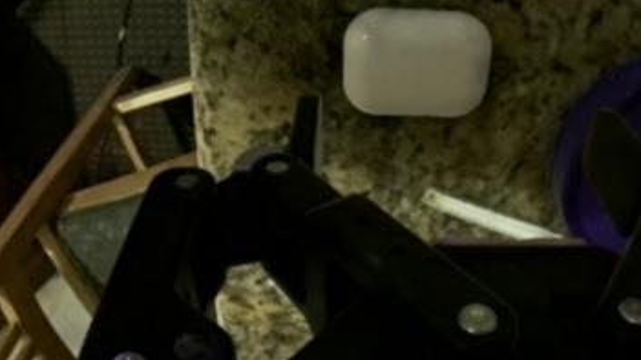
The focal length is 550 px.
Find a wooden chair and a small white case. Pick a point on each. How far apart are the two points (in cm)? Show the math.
Wooden chair: at (75, 245), depth ≈ 72.7 cm
Small white case: at (444, 77), depth ≈ 21.5 cm
Gap across the image ≈ 46.3 cm
Depth gap = 72.7 - 21.5 = 51.2 cm
Distance = √(gap across the image² + depth gap²) = √(46.3² + 51.2²) = 69.0 cm
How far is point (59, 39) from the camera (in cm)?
120.6
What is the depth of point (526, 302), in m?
0.085
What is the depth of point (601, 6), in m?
0.221
